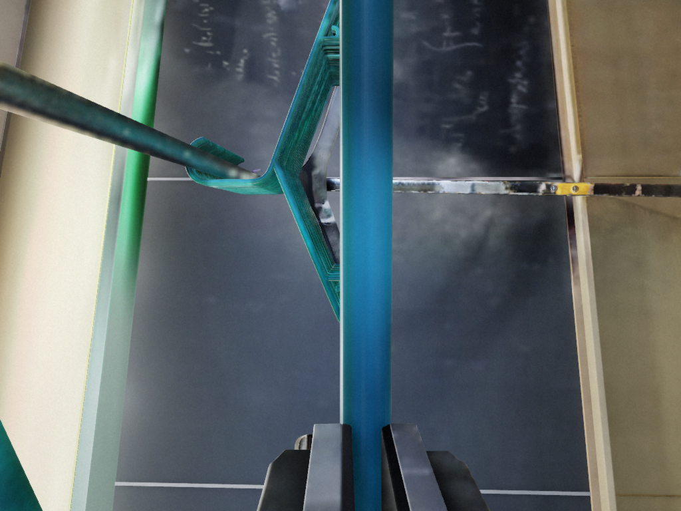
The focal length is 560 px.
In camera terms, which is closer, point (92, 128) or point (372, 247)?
point (372, 247)

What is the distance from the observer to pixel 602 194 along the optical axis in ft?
3.53

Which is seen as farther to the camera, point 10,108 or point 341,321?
point 10,108

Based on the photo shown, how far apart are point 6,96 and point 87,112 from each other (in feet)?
0.28

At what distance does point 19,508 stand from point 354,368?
0.209 ft

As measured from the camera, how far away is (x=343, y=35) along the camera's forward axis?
0.09 m

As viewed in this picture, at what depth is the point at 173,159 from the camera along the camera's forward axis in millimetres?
586

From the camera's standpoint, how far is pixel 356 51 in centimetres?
9.0

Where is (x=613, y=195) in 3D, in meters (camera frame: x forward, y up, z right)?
(1.077, 0.114, 0.524)

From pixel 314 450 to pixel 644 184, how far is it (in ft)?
3.80

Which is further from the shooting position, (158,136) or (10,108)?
(158,136)

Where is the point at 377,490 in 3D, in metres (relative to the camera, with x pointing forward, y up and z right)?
(0.095, -0.040, 0.006)

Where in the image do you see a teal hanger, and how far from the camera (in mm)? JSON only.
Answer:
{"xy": [361, 263], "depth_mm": 92}

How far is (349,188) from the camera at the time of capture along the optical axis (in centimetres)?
9.2

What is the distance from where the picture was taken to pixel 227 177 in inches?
32.53

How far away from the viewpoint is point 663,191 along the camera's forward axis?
1.07m

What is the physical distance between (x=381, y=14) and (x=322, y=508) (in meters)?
0.07

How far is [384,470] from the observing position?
0.292 ft
